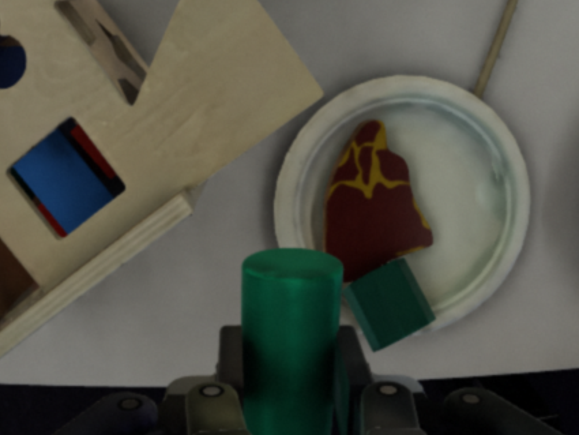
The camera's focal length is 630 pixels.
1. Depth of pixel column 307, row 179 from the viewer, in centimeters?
35.2 cm
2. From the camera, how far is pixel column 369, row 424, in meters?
0.125 m
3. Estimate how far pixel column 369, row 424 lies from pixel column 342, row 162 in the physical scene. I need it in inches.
9.1 in
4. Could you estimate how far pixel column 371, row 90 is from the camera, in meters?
0.336 m
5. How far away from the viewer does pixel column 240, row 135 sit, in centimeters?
22.4 cm
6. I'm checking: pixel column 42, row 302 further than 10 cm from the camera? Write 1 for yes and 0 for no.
1
